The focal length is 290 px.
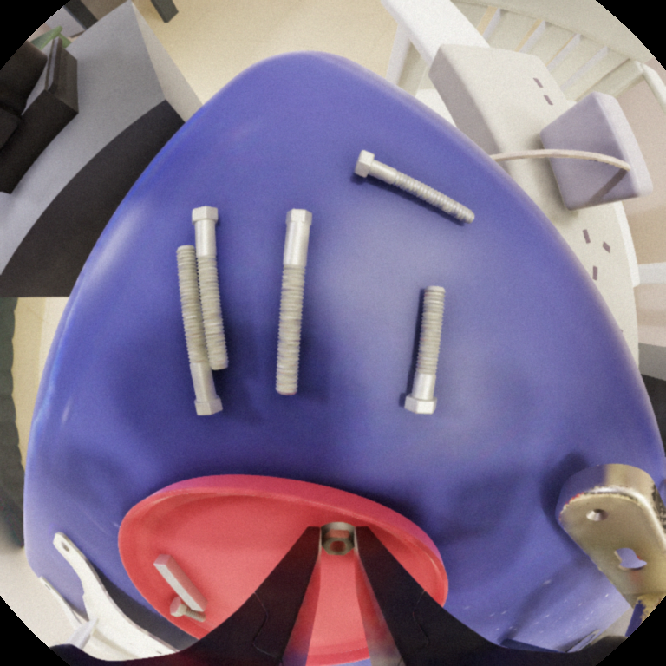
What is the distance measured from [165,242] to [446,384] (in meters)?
0.089

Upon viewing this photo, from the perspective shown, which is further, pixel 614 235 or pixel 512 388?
pixel 614 235

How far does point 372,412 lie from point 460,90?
0.180m

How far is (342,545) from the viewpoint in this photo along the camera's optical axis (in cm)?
7.5

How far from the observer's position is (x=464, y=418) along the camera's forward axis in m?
0.076

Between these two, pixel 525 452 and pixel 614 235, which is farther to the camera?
pixel 614 235

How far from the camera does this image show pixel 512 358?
7.5 centimetres

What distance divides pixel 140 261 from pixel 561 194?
7.59 inches

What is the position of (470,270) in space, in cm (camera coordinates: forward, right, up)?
(7.3, 3.8, 1.7)

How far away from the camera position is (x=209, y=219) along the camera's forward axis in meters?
0.066

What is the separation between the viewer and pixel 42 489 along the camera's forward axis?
8.2 centimetres

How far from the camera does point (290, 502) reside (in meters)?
0.076

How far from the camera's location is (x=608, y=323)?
76 millimetres

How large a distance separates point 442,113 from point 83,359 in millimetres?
500

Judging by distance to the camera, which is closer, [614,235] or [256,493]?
[256,493]

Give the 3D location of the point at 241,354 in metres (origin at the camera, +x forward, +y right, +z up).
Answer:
(0.075, -0.024, -0.006)

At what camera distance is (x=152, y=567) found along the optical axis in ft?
0.262
